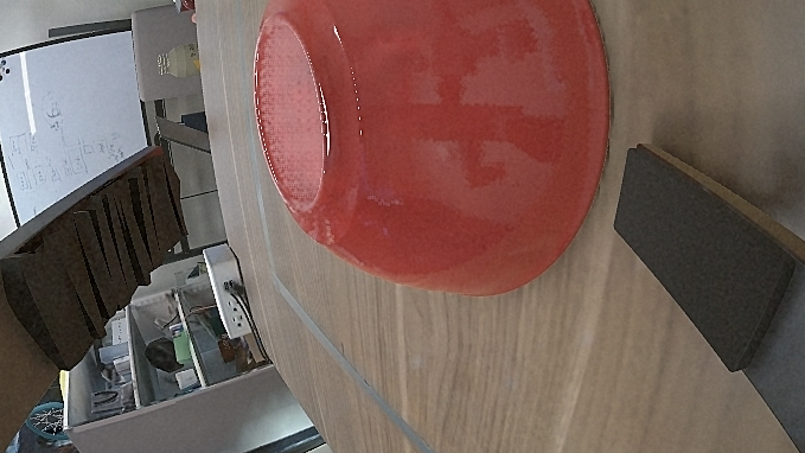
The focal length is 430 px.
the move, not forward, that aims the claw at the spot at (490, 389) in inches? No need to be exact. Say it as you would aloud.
Two inches right, four inches down
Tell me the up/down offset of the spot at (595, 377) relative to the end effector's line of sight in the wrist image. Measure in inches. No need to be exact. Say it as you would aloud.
Three inches down
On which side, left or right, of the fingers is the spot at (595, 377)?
Right
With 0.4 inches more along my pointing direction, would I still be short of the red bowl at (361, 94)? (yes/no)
Yes
